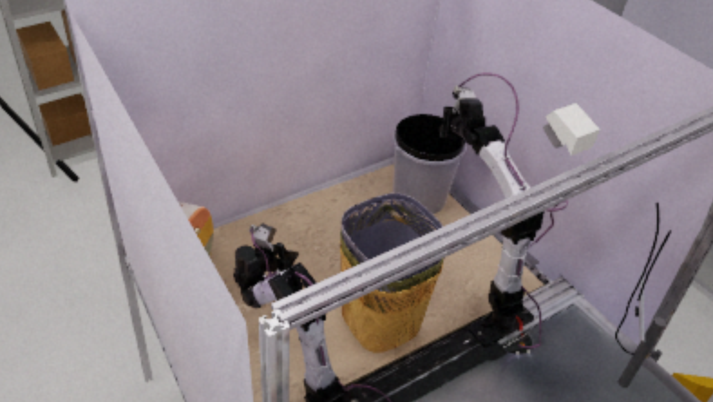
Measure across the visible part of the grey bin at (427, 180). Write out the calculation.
Real span ≈ 20.2 cm
Edges: (394, 171), (454, 179)
Span in pixels = √((454 − 394)² + (179 − 171)²) = 61 px
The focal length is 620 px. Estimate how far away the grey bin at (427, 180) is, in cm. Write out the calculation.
Distance from the camera = focal length × real span / span in pixels = 620 × 20.2 / 61 = 205.3 cm
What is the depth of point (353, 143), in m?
2.319
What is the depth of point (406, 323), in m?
1.704
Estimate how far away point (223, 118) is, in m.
1.952
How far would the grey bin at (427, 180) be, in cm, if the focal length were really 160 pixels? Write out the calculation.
Distance from the camera = focal length × real span / span in pixels = 160 × 20.2 / 61 = 53.0 cm
